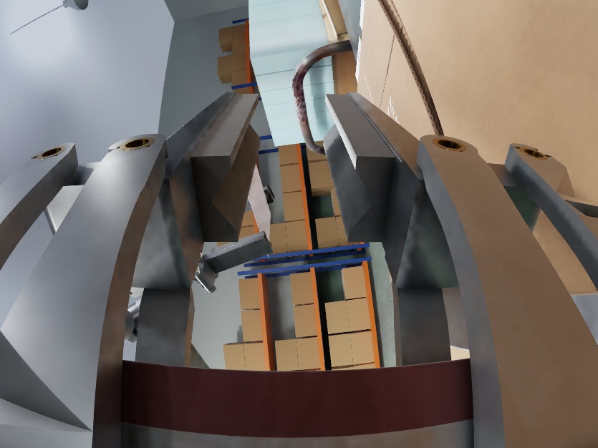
range the spot at pixel column 309, row 28 to the trolley at column 314, row 54 (inches):
5.5
far object the spot at pixel column 309, row 28 vs the spot at pixel column 444, row 38:
spot at pixel column 309, row 28
depth at the trolley at column 314, row 54 (inches):
30.2
the spot at pixel column 29, row 382-the spot at pixel column 427, row 325 closer to camera:
spot at pixel column 29, row 382
